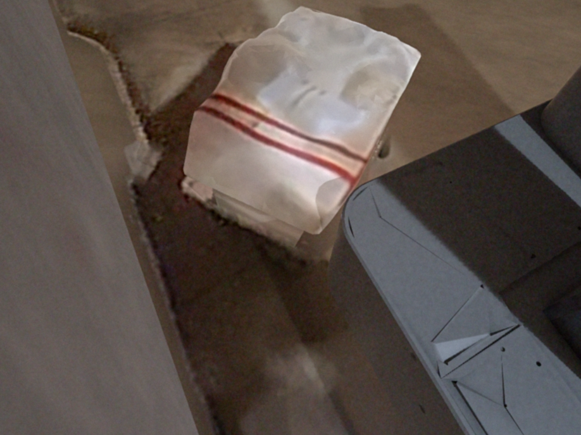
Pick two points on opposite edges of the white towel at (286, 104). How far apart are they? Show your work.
Actual size ≈ 21.7 cm
Opposite edges: (222, 72), (375, 148)
Size in pixels = sqrt((375 - 222)^2 + (148 - 72)^2) = 171 px
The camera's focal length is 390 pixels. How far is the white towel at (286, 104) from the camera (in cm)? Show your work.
Depth = focal length * actual size / size in pixels = 390 * 21.7 / 171 = 49.5 cm
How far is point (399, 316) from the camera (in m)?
0.34
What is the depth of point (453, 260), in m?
0.37
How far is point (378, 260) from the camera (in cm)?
36.6
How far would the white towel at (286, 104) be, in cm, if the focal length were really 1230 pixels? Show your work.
Depth = focal length * actual size / size in pixels = 1230 * 21.7 / 171 = 156.1 cm
